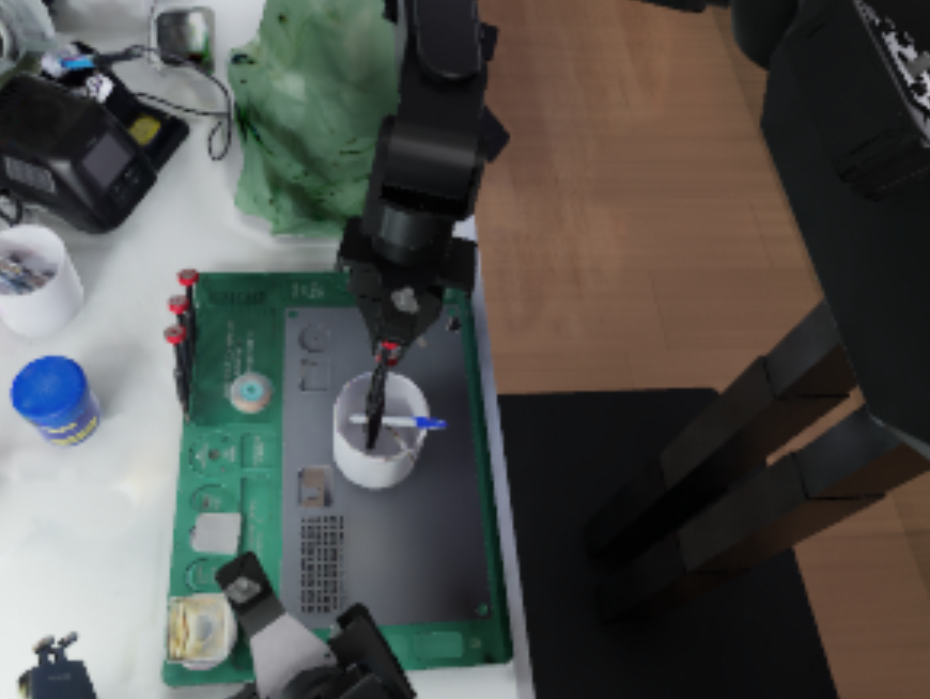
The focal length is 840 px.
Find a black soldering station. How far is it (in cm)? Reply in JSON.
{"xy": [43, 161], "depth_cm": 84.6}
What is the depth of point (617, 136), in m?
2.112
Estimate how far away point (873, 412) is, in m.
0.445
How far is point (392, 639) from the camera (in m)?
0.730
